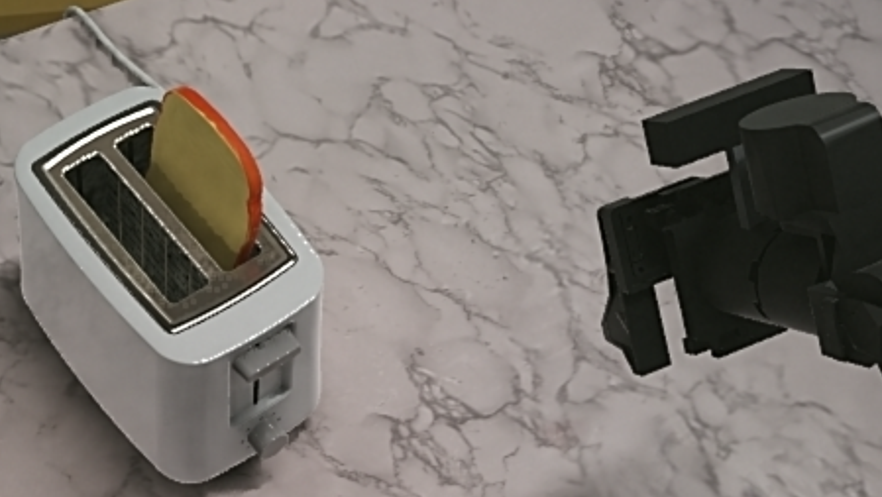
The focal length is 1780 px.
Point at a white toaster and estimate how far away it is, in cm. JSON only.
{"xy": [193, 366], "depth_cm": 111.7}
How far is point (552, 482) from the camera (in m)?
1.262
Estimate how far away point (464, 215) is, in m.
1.382
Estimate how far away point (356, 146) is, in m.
1.417
